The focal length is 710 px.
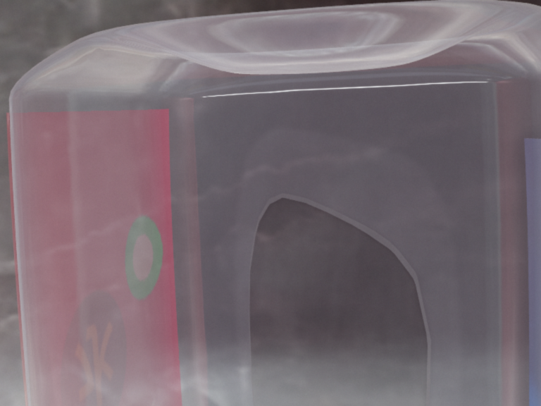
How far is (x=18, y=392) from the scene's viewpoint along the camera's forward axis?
5.37 inches

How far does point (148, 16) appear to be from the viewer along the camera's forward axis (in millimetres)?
122

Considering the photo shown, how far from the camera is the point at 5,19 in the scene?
0.127 m

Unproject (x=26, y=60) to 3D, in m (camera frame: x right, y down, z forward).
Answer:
(-0.043, -0.025, 0.127)

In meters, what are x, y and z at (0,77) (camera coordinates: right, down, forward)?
(-0.049, -0.022, 0.128)

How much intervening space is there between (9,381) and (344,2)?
0.306 feet

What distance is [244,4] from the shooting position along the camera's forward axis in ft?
0.388

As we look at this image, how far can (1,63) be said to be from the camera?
0.420 ft

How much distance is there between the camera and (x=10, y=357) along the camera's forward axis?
0.446ft

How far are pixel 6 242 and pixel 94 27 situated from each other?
0.043 m

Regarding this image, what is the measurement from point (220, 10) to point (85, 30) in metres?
0.024

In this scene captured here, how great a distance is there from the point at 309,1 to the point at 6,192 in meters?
0.065

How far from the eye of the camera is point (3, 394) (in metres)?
0.137

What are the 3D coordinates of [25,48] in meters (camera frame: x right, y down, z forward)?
(-0.044, -0.027, 0.127)

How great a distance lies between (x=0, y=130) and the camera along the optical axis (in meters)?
0.130

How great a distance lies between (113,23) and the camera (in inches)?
4.84

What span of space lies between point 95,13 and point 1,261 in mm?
49
